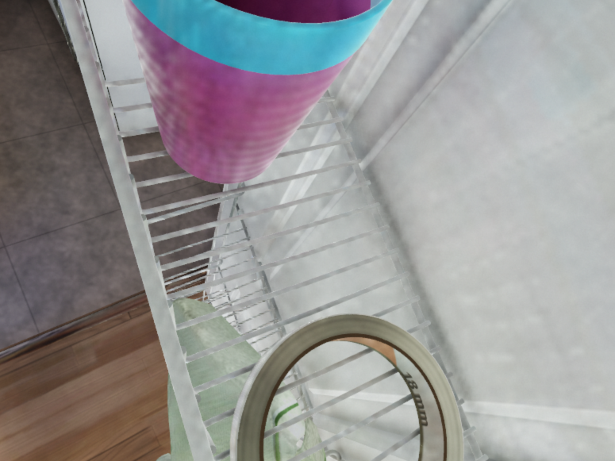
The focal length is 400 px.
Given the point at 498,455 and the round ring at 429,397, the farther one from the lens is the point at 498,455.
The scene depth at the point at 205,388 is 16 cm.
Between the point at 587,140 and the point at 429,302, the lens is nearest to the point at 587,140.
The offset in depth of the point at 440,331 relative to the point at 479,293 is 3 cm.
Looking through the camera, the point at 420,212 is about 19 cm away.
The actual distance between the round ring at 429,397 and the point at 420,212 is close to 8 cm.
